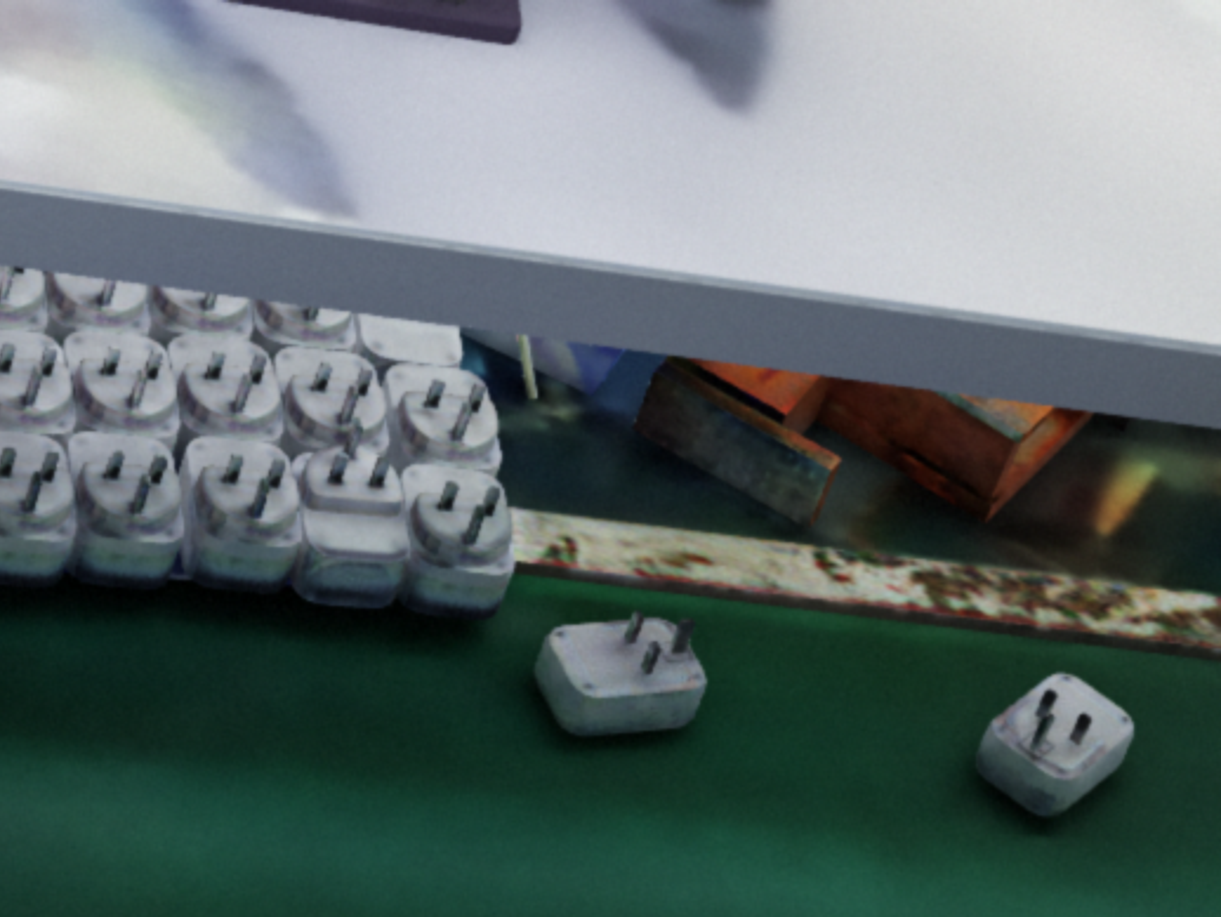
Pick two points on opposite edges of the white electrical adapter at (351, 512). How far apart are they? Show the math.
Actual span ≈ 9.5 cm
Edge pixels: (349, 605), (353, 422)
Span in pixels = √((353 - 349)² + (605 - 422)²) = 183 px
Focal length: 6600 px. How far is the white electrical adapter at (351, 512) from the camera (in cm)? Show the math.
Depth = focal length · actual span / span in pixels = 6600 · 9.5 / 183 = 342.6 cm
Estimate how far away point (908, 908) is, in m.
3.336
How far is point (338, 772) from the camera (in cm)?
330.6
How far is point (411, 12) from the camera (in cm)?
284.3
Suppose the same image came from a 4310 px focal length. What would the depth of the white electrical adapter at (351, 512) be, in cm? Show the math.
Depth = focal length · actual span / span in pixels = 4310 · 9.5 / 183 = 223.7 cm
